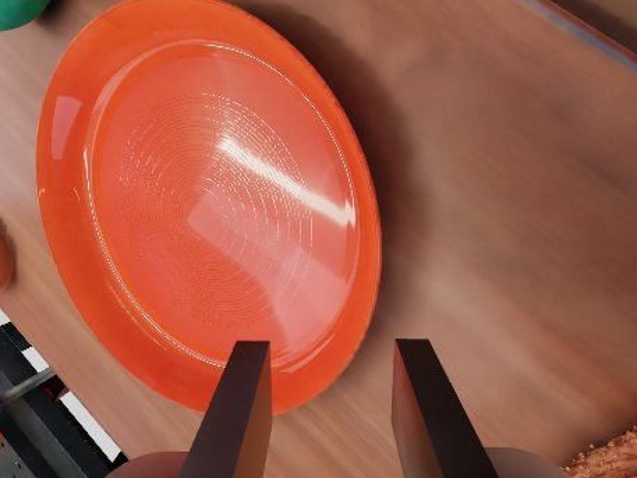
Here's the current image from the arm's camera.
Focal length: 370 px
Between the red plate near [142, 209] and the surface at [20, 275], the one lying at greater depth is the surface at [20, 275].
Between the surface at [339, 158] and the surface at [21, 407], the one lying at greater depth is the surface at [21, 407].
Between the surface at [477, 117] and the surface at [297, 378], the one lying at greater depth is the surface at [297, 378].
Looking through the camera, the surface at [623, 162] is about 108 mm away.
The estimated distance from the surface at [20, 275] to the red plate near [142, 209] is 148 mm.
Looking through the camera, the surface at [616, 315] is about 121 mm away.
